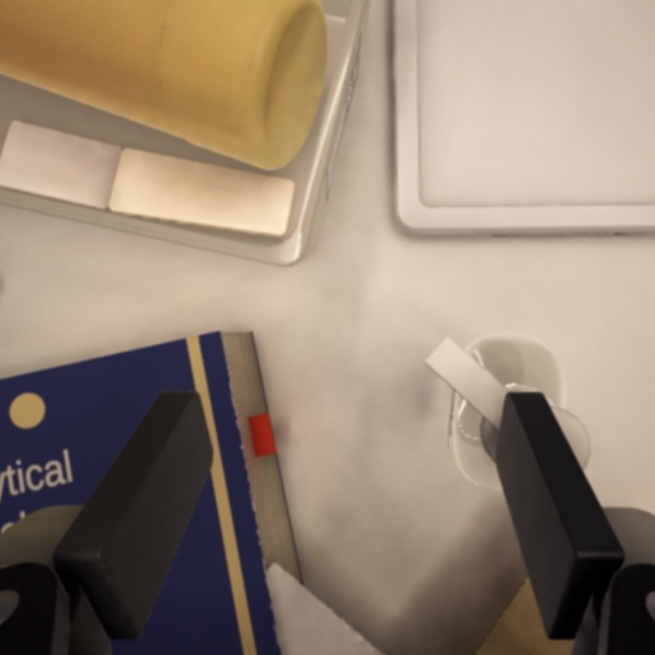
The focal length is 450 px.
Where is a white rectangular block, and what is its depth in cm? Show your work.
Location: (199, 198)
Edge pixels: (114, 179), (291, 213)
Size in pixels = √((291 − 114)² + (213 − 179)²) = 180 px
Real size ≈ 11.3 cm
Distance from the camera = focal length × real size ÷ size in pixels = 450 × 11.3 ÷ 180 = 28.2 cm
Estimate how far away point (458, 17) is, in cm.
28.5
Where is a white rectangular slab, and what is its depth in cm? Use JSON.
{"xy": [649, 69], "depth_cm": 28.0}
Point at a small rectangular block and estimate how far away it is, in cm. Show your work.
Location: (32, 154)
Edge pixels: (2, 151), (115, 178)
Size in pixels = √((115 − 2)² + (178 − 151)²) = 116 px
Real size ≈ 7.5 cm
Distance from the camera = focal length × real size ÷ size in pixels = 450 × 7.5 ÷ 116 = 29.1 cm
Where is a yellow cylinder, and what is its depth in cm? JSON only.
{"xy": [104, 33], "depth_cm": 20.6}
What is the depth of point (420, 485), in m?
0.273
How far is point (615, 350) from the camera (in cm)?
27.7
